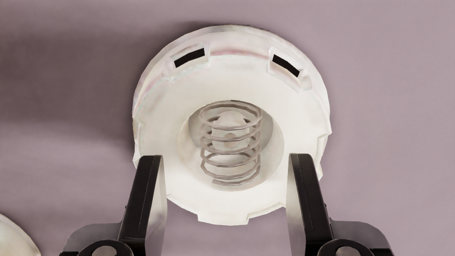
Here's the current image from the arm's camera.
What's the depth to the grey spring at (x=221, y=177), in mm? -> The camera is 152 mm from the grey spring at (x=221, y=177).
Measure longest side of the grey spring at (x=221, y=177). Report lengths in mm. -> 26 mm or so.
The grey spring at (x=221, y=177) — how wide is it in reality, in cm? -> 1.8 cm
